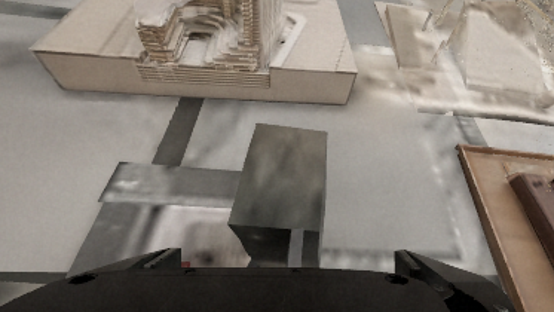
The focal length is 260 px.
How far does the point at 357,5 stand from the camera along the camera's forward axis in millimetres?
816

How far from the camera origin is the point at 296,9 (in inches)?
23.54

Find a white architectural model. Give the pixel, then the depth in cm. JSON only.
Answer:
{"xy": [476, 69], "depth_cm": 59.6}

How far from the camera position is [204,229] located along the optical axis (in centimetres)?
39.3

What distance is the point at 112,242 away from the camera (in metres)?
0.39

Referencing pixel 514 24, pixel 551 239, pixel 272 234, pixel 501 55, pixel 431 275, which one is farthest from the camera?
pixel 514 24

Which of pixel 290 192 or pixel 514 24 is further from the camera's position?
pixel 514 24

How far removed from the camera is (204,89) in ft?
1.74

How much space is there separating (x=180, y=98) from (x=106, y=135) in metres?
0.14

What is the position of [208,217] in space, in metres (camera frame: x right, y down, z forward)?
(-0.093, 0.087, 0.402)

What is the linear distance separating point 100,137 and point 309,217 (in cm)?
44.4

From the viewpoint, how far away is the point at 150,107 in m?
0.53

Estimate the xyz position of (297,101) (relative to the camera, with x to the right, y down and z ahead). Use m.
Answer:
(0.049, -0.116, 0.544)

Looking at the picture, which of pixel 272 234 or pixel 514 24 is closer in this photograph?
pixel 272 234

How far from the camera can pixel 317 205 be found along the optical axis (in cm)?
19.4

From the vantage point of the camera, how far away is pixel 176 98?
546 mm

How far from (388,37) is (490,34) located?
27.2 centimetres

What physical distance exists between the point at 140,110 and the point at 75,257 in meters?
0.26
